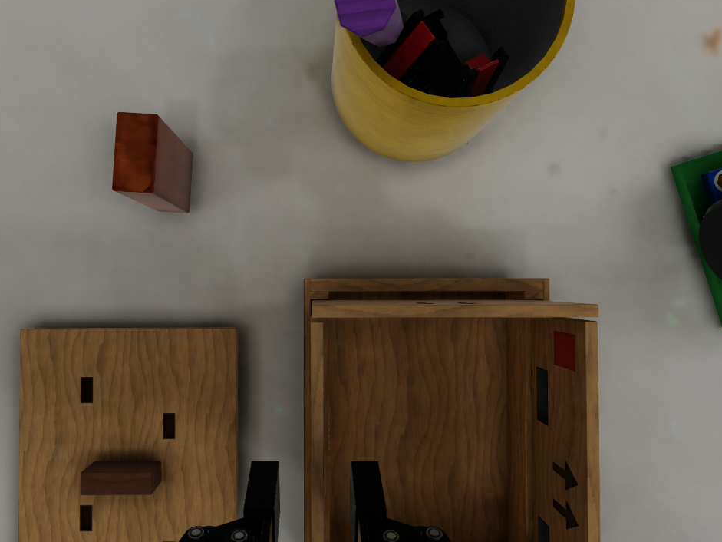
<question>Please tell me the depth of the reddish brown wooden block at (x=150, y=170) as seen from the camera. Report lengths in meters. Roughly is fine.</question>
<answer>0.19 meters</answer>
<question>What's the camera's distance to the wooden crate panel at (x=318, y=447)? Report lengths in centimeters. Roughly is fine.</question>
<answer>17 centimeters</answer>
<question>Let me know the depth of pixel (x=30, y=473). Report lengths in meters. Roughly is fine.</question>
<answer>0.23 meters</answer>
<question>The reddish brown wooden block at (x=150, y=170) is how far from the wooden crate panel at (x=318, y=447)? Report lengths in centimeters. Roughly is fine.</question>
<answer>11 centimeters</answer>
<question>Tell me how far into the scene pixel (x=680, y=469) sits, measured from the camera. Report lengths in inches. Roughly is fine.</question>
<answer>11 inches</answer>
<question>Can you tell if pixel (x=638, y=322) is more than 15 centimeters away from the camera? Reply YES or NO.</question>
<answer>YES</answer>
